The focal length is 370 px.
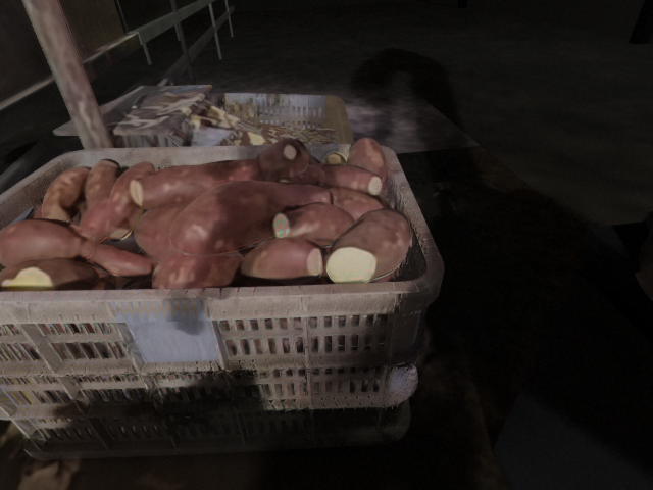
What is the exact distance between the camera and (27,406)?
44.1cm

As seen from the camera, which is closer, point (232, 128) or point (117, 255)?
point (117, 255)

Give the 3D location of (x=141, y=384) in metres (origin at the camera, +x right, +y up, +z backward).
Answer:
(-0.208, -0.156, -0.418)

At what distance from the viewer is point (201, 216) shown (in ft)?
1.156

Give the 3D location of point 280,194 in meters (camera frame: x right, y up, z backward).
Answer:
(-0.049, 0.054, -0.397)

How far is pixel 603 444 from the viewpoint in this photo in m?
0.284

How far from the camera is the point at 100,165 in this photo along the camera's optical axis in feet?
1.730

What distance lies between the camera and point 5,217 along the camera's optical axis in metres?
0.464

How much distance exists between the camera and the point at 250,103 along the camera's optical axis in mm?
972

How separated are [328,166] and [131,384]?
37.0 cm

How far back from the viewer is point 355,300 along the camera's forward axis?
33.4 cm

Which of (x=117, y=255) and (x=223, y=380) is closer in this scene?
(x=223, y=380)

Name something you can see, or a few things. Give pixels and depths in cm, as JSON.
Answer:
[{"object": "reddish sweet potato", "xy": [260, 209], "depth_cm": 36.6}]

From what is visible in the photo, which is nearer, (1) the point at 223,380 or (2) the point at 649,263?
(2) the point at 649,263

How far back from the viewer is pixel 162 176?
46.8cm

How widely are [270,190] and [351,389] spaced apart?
0.271 meters

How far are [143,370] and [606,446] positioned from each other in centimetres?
41.6

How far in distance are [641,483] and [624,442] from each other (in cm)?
2.5
